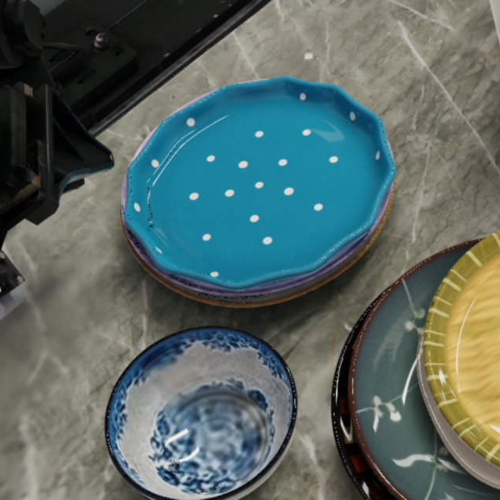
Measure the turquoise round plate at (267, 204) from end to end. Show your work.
Real size ≈ 19.6 cm
Edge pixels: (124, 219), (388, 147)
Size in the image = √((388 - 124)² + (219 - 147)²) = 274 px
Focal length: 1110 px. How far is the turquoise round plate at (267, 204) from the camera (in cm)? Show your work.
Distance from the camera = focal length × real size / size in the image = 1110 × 19.6 / 274 = 79.4 cm
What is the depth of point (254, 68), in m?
0.93
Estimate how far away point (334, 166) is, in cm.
81.1
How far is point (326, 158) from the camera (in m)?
0.82
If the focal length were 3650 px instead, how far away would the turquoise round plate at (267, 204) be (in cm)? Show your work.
Distance from the camera = focal length × real size / size in the image = 3650 × 19.6 / 274 = 261.1 cm
